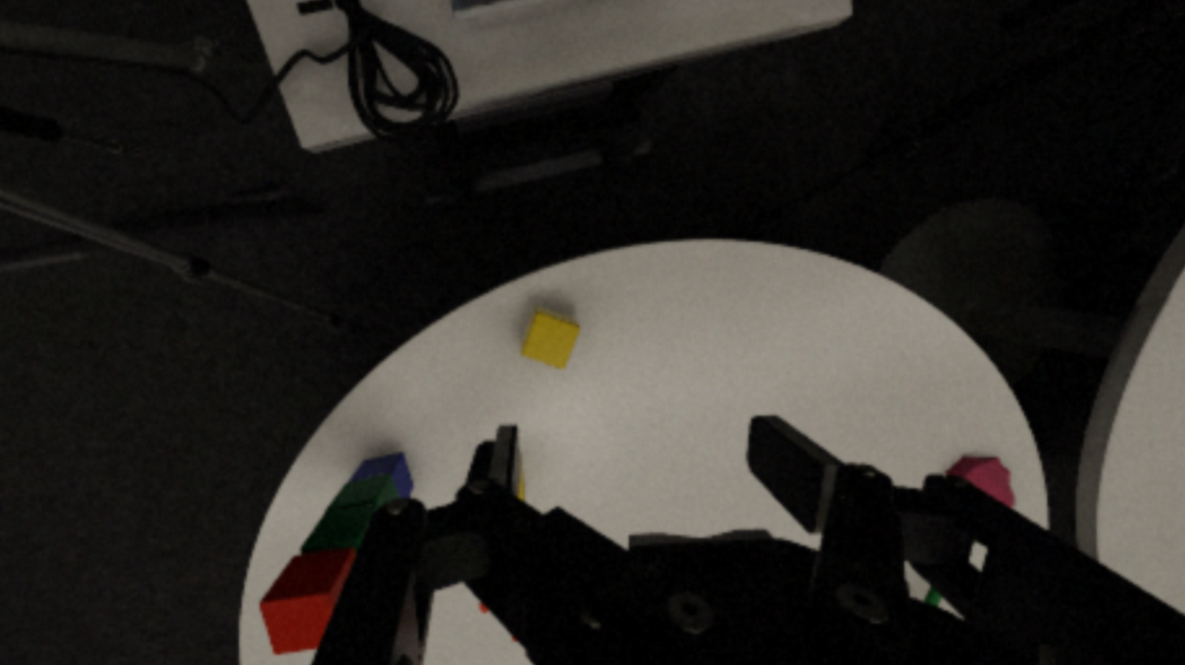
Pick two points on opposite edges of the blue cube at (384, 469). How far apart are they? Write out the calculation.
Actual size ≈ 6.0 cm
Edges: (361, 463), (412, 478)
Size in the image = √((412 − 361)² + (478 − 463)²) = 53 px
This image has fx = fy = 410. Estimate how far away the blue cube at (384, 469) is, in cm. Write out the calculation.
Depth = focal length × actual size ÷ size in the image = 410 × 6.0 ÷ 53 = 46.4 cm
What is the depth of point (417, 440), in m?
0.493
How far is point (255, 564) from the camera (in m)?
0.508
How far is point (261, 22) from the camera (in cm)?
39.5
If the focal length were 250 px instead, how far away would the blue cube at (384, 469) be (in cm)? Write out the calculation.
Depth = focal length × actual size ÷ size in the image = 250 × 6.0 ÷ 53 = 28.3 cm
